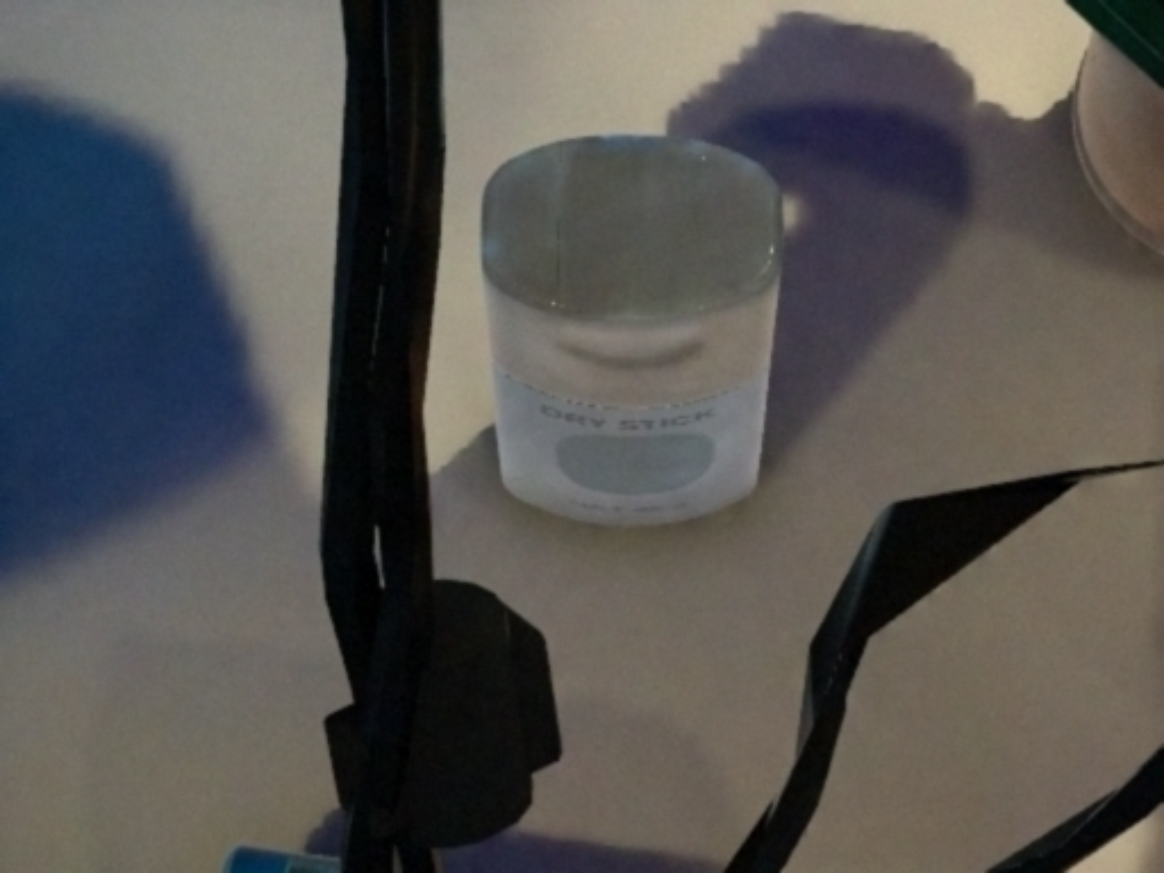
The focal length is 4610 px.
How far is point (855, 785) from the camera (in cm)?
78.2
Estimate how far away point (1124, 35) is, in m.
0.535
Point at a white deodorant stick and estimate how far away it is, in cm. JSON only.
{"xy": [703, 439], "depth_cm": 74.7}
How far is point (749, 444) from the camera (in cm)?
76.2
